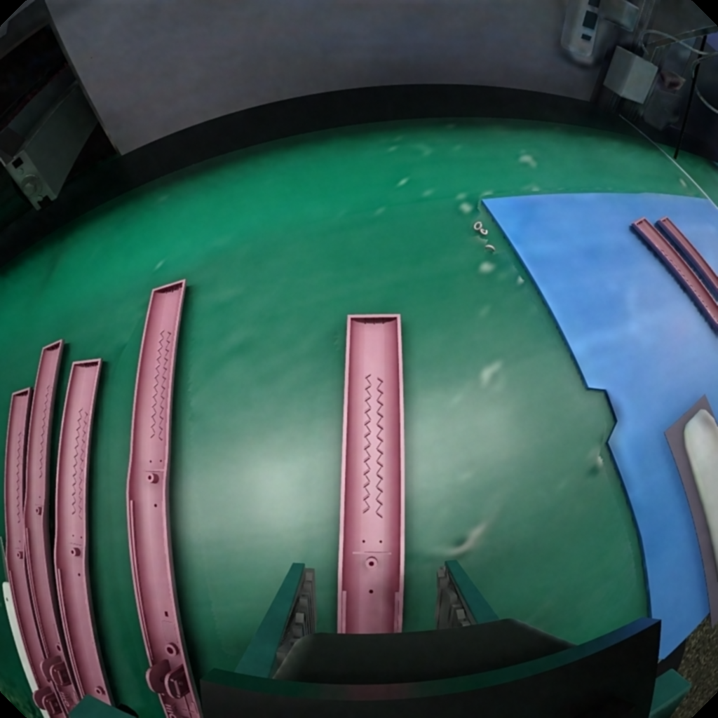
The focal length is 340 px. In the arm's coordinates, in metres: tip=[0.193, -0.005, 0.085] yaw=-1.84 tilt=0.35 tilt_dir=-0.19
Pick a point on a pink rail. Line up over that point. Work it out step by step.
Pink rail: pixel (360, 593)
Where the gripper would land: (373, 571)
Error right in the image ≈ -0.007 m
Error up in the image ≈ -0.011 m
Image right, in the arm's axes = (cos(yaw), sin(yaw)) = (cos(-1.84), sin(-1.84)) = (-0.266, -0.964)
Image up, in the arm's axes = (-sin(yaw), cos(yaw)) = (0.964, -0.266)
Move = error right × image right + error up × image up = -0.007 × (-0.266, -0.964) + (-0.011) × (0.964, -0.266) = (-0.009, 0.010) m
Target = tip + move = (0.193, -0.005) + (-0.009, 0.010) = (0.184, 0.005) m
Distance to move = √((-0.009)² + 0.010²) = 0.013 m
Already lined up (within 0.02 m)? 0.013 < 0.02, so yes
